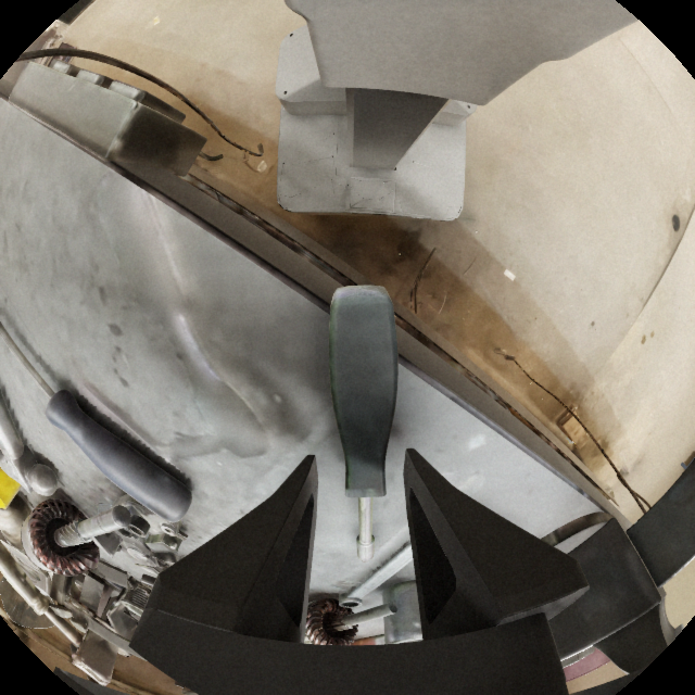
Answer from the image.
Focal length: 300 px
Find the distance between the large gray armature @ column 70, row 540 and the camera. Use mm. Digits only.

125

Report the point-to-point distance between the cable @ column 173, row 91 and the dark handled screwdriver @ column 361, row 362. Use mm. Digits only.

446

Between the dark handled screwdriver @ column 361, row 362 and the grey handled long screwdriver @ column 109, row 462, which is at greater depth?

grey handled long screwdriver

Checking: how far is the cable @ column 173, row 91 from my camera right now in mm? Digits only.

249

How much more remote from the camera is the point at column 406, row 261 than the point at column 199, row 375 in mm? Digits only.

911

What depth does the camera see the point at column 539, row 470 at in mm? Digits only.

130

